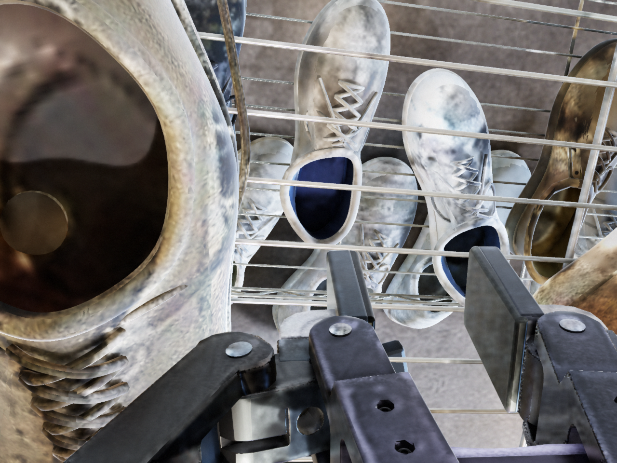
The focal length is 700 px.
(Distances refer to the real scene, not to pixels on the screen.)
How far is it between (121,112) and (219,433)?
0.168 metres

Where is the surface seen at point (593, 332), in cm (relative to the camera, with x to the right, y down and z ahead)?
(5.1, 1.8, 12.4)

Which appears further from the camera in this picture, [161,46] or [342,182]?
[342,182]

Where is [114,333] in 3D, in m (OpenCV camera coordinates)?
(-0.063, 0.033, 0.227)

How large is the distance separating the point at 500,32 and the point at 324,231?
15.43 inches

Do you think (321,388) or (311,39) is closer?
(321,388)

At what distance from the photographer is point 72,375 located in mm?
217

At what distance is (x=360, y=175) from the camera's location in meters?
0.699

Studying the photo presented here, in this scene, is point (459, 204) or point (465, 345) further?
point (465, 345)

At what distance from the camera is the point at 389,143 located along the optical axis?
36.87 inches

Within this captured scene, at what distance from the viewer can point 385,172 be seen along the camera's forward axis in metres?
0.784

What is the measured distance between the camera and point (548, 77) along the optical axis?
0.325m

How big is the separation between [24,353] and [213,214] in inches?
2.97

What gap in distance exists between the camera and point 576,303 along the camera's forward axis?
0.335 meters

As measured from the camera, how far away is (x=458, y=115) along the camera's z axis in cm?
71.5

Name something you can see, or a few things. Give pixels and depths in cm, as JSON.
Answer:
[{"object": "wire shoe rack", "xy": [605, 111], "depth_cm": 34.0}]

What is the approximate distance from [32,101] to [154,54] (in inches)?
2.65

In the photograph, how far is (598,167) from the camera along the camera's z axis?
737 millimetres
